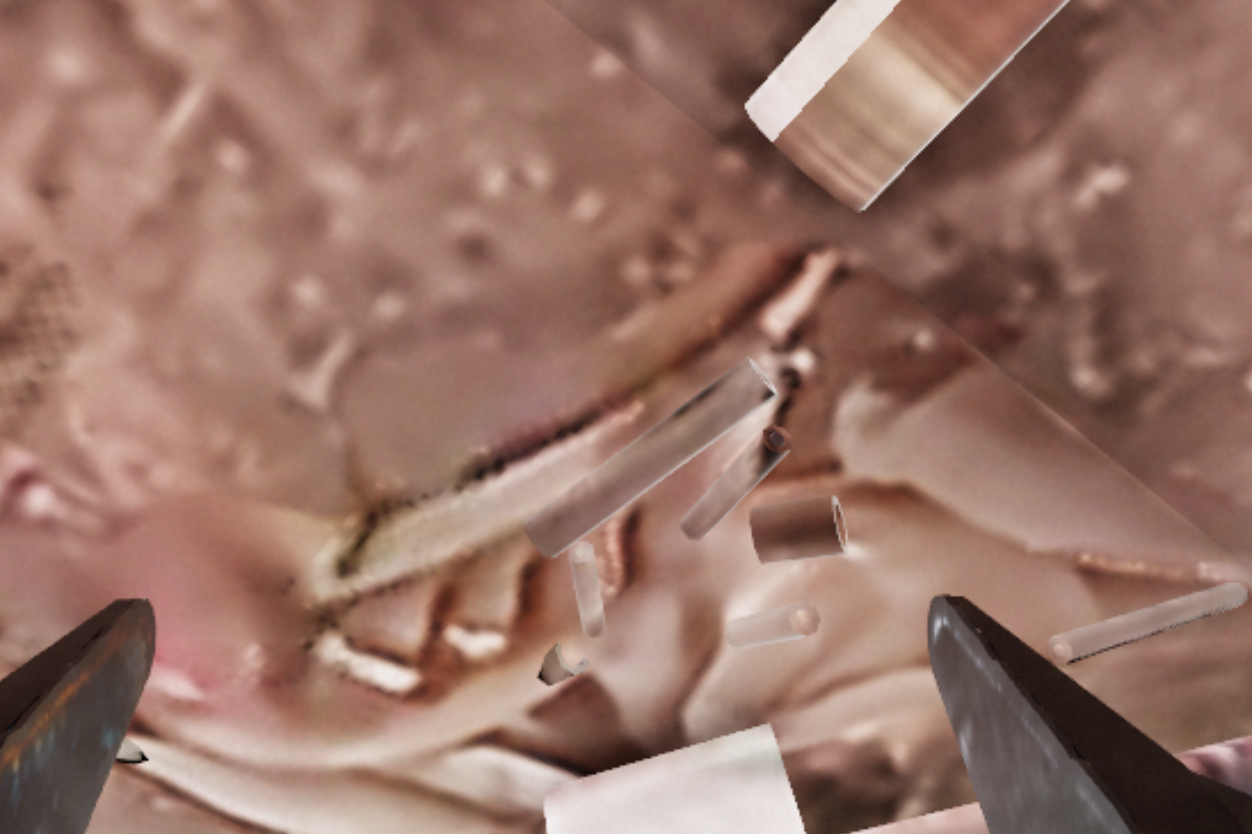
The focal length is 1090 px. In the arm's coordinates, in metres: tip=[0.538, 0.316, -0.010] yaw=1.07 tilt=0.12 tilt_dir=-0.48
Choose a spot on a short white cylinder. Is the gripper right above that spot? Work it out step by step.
Short white cylinder: pixel (713, 832)
Spot straight below the gripper: (551, 282)
Offset right in the image ≈ 0.028 m
Offset up in the image ≈ -0.092 m
Image right, in the arm's axes = (cos(yaw), sin(yaw)) = (cos(1.07), sin(1.07)) = (0.480, 0.877)
Image up, in the arm's axes = (-sin(yaw), cos(yaw)) = (-0.877, 0.480)
Move = offset right × image right + offset up × image up = 0.028 × (0.480, 0.877) + (-0.092) × (-0.877, 0.480) = (0.094, -0.020) m
New position = tip + move = (0.538, 0.316) + (0.094, -0.020) = (0.632, 0.296) m
Distance to move = √(0.094² + (-0.020)²) = 0.096 m
Lined up (within 0.02 m)? 0.096 ≥ 0.02, so no
